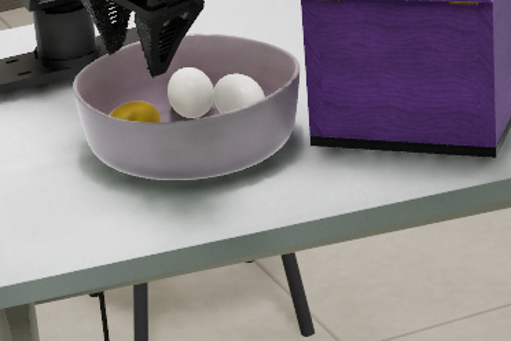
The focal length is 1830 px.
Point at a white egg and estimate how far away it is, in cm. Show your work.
Pixel: (195, 84)
Opposite edges: (190, 67), (190, 118)
Size in the image = 118 - 67 = 51 px
True size: about 5.0 cm
Depth = focal length * true size / size in the image = 1830 * 5.0 / 51 = 179.4 cm
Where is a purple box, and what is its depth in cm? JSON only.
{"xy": [447, 81], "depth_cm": 159.4}
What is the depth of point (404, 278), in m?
2.934
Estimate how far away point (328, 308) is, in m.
2.876
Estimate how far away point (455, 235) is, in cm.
304.3
